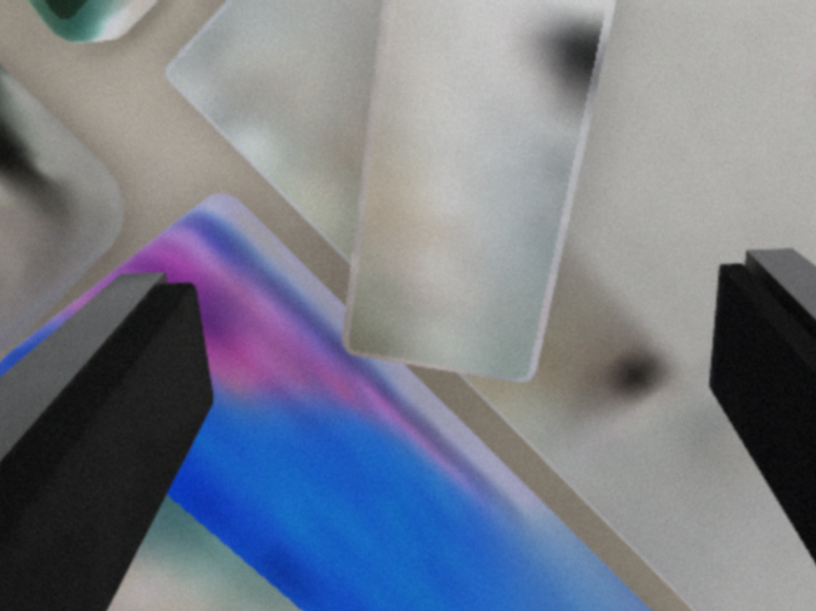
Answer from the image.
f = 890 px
1. Relative move from jaws to pixel (34, 130)?
A. left 74 mm, then up 3 mm, then forward 85 mm
B. right 74 mm, then up 3 mm, then forward 85 mm
A. left 74 mm, then up 3 mm, then forward 85 mm
2. how far is the hand from the small white box near (427, 220) at the finger tips
A. 126 mm
B. 73 mm
B. 73 mm
3. left/right distance from the fingertips to pixel (282, 243)
A. right 33 mm
B. left 33 mm
B. left 33 mm
4. How far is it, along the gripper's heading, from the fingertips to pixel (282, 243)?
A. 92 mm
B. 47 mm
A. 92 mm
